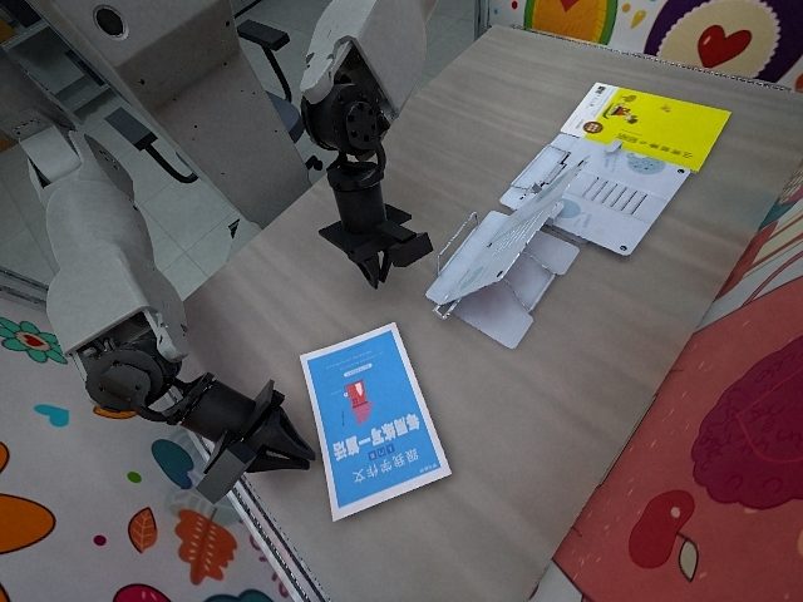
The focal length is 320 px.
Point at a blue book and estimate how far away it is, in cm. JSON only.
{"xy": [364, 401], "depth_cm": 46.0}
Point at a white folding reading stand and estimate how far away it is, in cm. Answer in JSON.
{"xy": [520, 269], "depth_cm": 52.4}
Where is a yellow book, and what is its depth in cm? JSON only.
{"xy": [645, 119], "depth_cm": 60.7}
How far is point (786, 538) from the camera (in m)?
0.16
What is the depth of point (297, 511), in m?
0.43
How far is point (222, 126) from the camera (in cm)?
57.1
